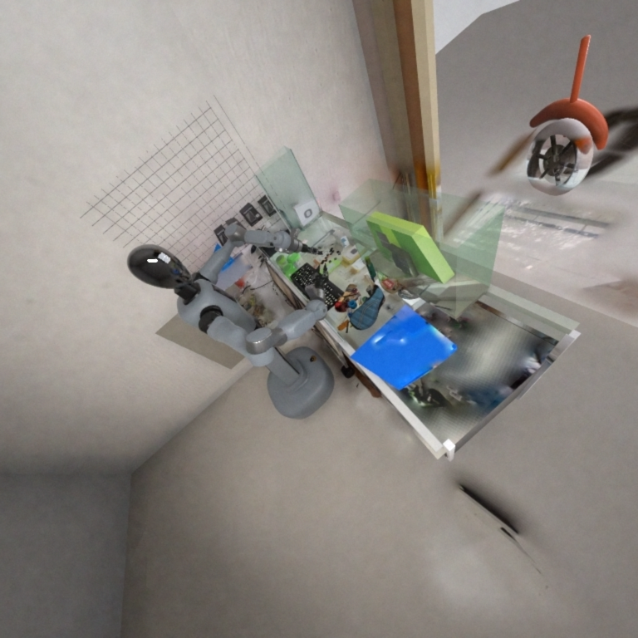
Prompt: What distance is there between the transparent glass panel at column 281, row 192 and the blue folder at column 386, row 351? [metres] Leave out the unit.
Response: 1.28

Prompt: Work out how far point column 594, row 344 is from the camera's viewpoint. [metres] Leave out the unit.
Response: 1.38

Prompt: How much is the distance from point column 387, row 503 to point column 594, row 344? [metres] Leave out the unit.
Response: 1.61

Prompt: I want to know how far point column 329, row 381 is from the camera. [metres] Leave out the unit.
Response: 1.84

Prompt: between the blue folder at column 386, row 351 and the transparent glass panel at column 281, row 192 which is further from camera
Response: transparent glass panel

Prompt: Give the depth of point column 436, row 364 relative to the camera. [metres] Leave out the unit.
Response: 0.83

